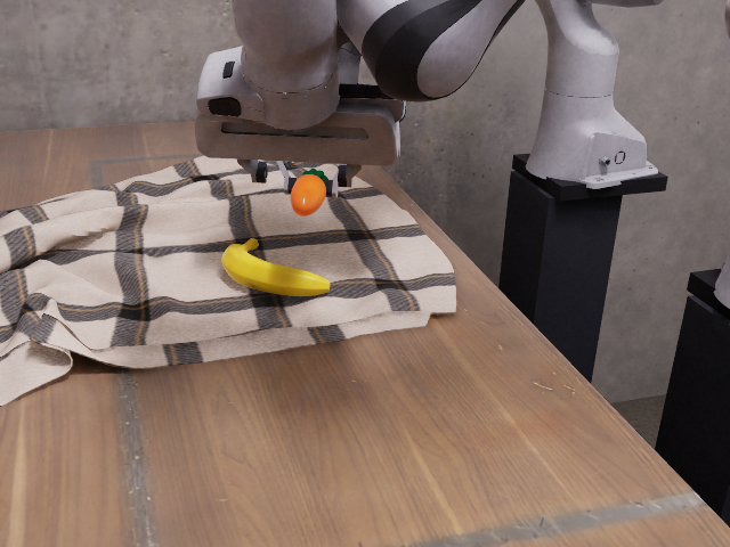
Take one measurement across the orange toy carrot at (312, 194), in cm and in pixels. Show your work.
Actual size ≈ 3.7 cm
Edge pixels: (294, 185), (323, 200)
Size in the image = √((323 - 294)² + (200 - 185)²) = 33 px
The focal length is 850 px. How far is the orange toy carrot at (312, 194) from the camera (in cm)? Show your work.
Depth = focal length × actual size / size in the image = 850 × 3.7 / 33 = 95.3 cm
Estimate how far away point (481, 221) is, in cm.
203.4
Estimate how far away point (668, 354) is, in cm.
238.1
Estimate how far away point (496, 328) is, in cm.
99.1
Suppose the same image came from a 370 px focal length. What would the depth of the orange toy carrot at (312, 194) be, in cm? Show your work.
Depth = focal length × actual size / size in the image = 370 × 3.7 / 33 = 41.5 cm
